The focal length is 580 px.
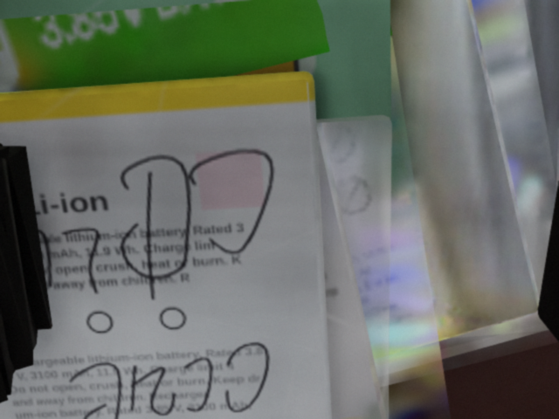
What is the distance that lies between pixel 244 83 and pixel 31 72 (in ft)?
0.115

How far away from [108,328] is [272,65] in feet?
0.175

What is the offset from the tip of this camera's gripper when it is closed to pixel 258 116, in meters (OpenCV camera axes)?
(-0.005, -0.018, 0.007)

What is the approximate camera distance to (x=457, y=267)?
0.108 meters

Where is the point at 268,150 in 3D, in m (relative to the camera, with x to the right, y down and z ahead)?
(-0.002, -0.009, 0.091)

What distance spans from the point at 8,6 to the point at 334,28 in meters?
0.051

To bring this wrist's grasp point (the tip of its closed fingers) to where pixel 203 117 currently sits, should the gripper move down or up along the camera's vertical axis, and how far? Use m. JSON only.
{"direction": "up", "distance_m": 0.018}

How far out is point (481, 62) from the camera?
97 millimetres

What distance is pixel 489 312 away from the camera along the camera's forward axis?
0.362ft

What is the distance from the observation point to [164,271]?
98 millimetres

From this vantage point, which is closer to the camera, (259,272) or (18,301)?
(18,301)

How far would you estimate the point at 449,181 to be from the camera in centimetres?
10.3

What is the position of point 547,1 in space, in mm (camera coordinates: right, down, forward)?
(46, -36, 98)

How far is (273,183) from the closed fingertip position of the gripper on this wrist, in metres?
0.013

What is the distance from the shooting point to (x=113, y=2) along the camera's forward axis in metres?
0.089

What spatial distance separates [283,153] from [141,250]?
0.029m

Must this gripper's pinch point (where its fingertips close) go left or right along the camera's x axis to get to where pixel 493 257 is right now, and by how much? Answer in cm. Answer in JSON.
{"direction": "right", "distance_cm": 3.8}

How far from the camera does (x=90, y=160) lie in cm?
9.2

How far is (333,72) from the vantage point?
0.092 metres

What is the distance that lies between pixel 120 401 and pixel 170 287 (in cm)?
2.5

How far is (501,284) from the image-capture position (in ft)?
0.356

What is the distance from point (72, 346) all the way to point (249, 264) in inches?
1.40

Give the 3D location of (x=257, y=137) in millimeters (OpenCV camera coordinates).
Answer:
(-4, -11, 90)

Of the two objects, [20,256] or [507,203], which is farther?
[507,203]

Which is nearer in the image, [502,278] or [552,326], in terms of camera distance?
[552,326]
